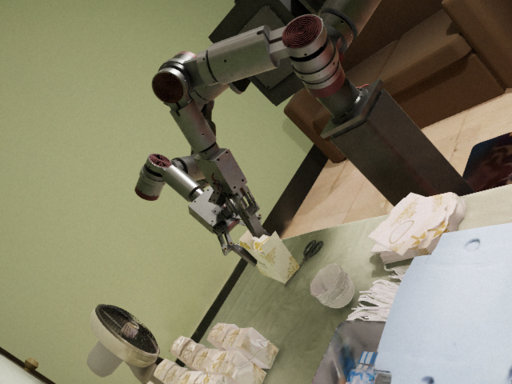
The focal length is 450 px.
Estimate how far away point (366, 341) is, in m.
0.786
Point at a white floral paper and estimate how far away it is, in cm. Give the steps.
Pixel: (410, 211)
Opposite edges: (385, 246), (432, 199)
Span in pixels = √((432 − 385)² + (246 − 199)²) = 66 px
True span ≈ 13.4 cm
Distance = focal length × true span / span in pixels = 450 × 13.4 / 66 = 91.4 cm
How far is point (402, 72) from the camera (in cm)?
250.8
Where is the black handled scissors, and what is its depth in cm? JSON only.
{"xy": [310, 253], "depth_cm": 119.5}
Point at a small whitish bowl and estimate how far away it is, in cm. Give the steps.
Pixel: (326, 282)
Opposite edges: (312, 294), (339, 267)
Span in pixels = √((339 − 312)² + (294 − 267)²) = 38 px
True span ≈ 8.0 cm
Distance = focal length × true span / span in pixels = 450 × 8.0 / 38 = 94.7 cm
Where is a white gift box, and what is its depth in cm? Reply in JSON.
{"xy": [271, 257], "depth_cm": 93.9}
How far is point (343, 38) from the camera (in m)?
0.763
